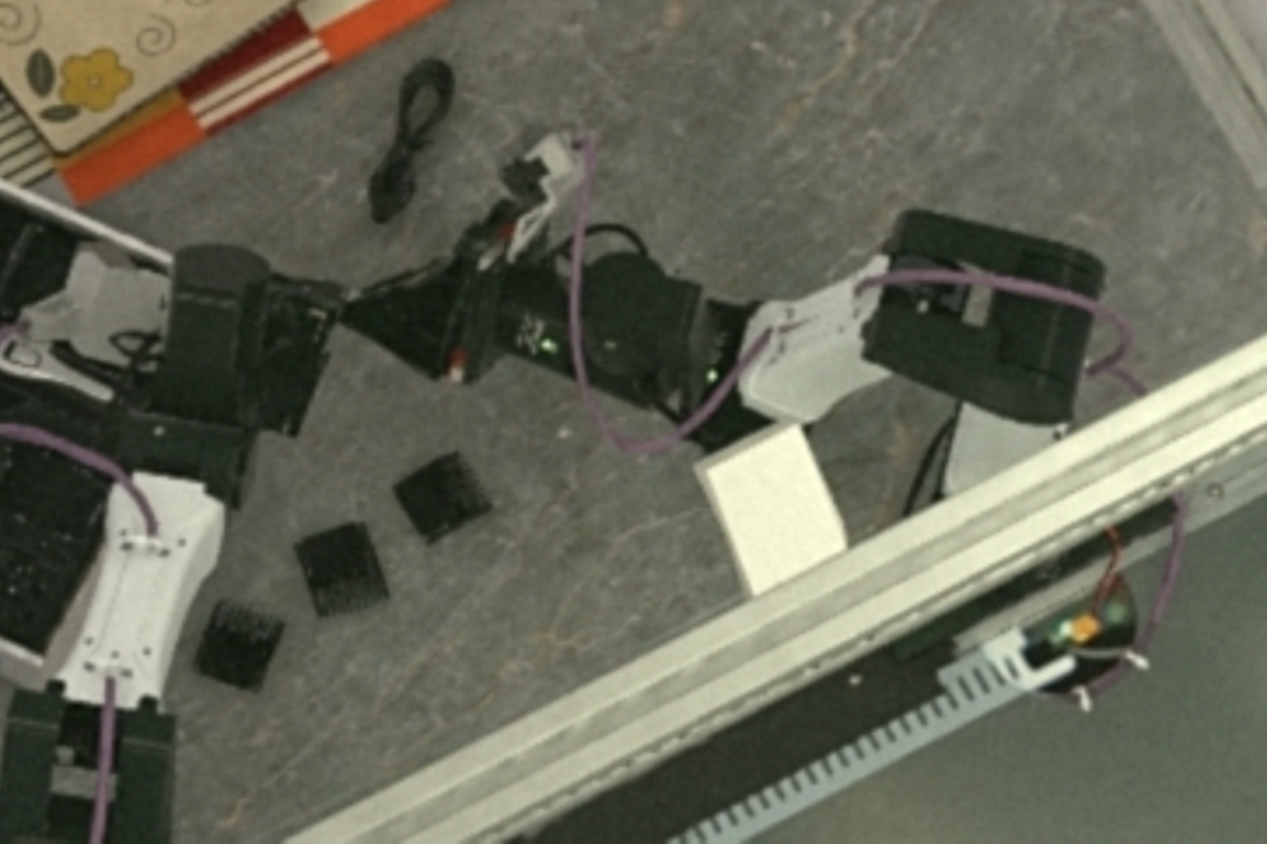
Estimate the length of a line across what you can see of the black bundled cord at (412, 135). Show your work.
True size ≈ 11.1 cm
Opposite edges: (386, 220), (436, 59)
Size in pixels = sqrt((436 - 386)^2 + (220 - 59)^2) = 169 px
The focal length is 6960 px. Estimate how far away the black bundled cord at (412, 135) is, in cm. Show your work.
Distance = focal length * true size / size in pixels = 6960 * 11.1 / 169 = 457.1 cm
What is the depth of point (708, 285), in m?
4.389
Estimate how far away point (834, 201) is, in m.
4.418
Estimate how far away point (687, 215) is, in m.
4.406
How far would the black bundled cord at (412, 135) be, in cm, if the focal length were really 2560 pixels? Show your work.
Distance = focal length * true size / size in pixels = 2560 * 11.1 / 169 = 168.1 cm
